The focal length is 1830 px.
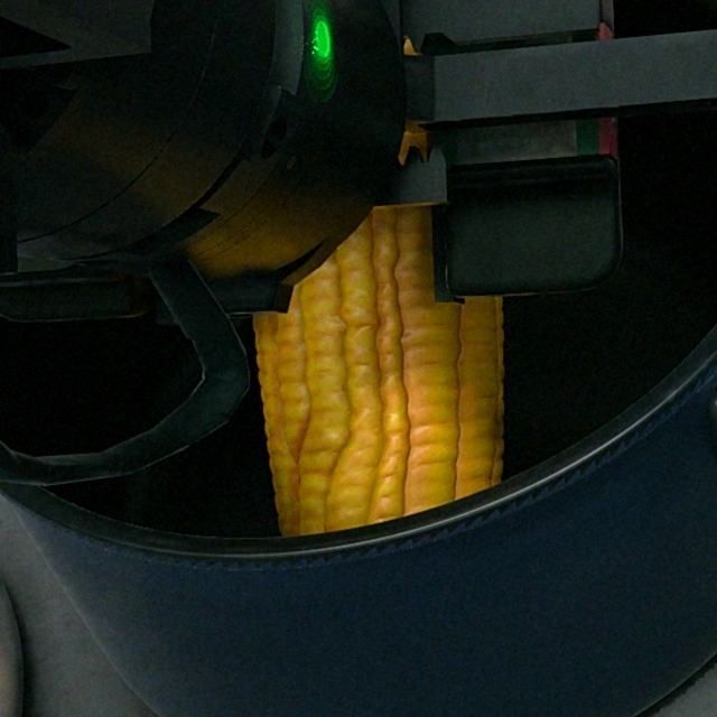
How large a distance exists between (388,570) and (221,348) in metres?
0.06

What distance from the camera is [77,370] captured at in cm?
40.7

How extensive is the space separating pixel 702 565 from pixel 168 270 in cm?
12.8

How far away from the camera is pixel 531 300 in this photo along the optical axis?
0.43 metres

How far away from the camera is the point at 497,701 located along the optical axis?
0.32m

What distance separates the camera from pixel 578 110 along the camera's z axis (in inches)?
10.79

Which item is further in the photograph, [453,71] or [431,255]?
[431,255]

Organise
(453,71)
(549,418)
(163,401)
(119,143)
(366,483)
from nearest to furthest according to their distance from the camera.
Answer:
1. (119,143)
2. (453,71)
3. (366,483)
4. (549,418)
5. (163,401)

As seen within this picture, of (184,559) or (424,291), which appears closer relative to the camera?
(184,559)

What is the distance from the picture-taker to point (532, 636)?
1.024ft

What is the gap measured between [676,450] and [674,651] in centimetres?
5.3

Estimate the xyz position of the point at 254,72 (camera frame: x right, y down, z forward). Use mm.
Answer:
(-12, -34, 215)

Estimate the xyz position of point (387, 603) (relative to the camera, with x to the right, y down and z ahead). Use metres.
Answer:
(0.005, 0.040, 0.297)

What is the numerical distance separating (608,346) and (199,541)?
0.15 meters

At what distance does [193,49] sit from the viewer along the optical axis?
0.650 feet

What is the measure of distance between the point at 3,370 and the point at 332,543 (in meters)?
0.12

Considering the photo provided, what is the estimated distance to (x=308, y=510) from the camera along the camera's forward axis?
13.26 inches

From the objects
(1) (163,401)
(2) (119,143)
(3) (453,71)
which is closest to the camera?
(2) (119,143)

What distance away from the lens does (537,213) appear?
0.29 m

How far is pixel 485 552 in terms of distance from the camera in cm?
29.2

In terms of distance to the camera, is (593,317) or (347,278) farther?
(593,317)

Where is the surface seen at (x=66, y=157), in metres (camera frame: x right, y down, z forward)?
(-0.030, -0.021, 0.188)

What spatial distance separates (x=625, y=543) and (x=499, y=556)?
0.083ft
